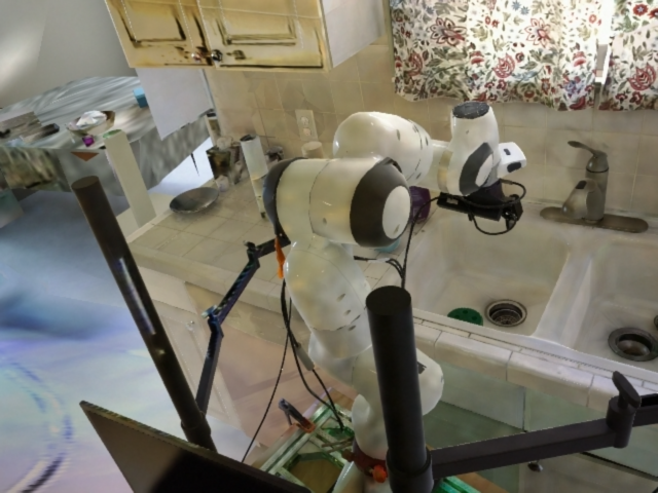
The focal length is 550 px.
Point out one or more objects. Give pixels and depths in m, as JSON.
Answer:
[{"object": "faucet", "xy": [586, 191], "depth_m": 1.230}, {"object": "dark saucer", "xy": [184, 199], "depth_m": 1.966}]

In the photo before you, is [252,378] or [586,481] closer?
[586,481]

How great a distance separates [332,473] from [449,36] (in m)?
1.096

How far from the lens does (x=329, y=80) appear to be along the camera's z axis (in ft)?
5.667

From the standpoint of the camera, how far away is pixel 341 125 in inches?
30.39

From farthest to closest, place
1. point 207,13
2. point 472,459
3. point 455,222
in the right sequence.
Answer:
point 455,222, point 207,13, point 472,459

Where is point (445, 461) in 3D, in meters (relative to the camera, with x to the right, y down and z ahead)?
(0.121, 0.224, 0.569)

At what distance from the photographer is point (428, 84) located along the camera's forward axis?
1490 mm

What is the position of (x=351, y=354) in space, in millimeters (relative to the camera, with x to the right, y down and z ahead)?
(33, 161, 812)

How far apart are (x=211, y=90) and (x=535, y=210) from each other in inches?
48.42

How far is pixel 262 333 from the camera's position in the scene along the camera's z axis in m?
1.554

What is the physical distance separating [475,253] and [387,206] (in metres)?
1.041

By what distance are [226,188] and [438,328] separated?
3.442 feet

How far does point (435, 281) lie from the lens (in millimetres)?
1624

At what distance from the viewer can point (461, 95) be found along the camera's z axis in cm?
144.3

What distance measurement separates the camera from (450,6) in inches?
53.26

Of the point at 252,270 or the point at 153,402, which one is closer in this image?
the point at 252,270

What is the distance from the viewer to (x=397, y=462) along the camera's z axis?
55.2 centimetres
